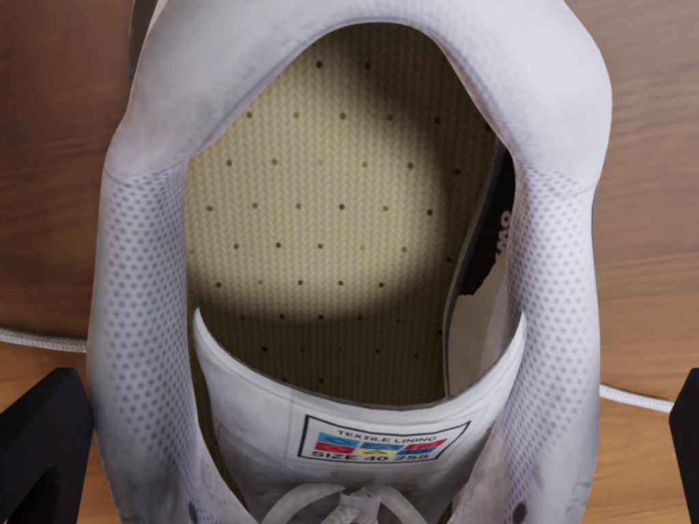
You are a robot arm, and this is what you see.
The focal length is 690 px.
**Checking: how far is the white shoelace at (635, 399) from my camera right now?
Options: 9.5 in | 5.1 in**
9.5 in

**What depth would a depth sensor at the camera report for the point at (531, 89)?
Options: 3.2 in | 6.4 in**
3.2 in

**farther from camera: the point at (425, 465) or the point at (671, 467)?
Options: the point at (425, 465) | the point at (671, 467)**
the point at (671, 467)

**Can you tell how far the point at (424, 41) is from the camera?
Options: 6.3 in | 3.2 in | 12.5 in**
6.3 in

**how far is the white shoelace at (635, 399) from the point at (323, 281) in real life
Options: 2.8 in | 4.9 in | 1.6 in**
4.9 in

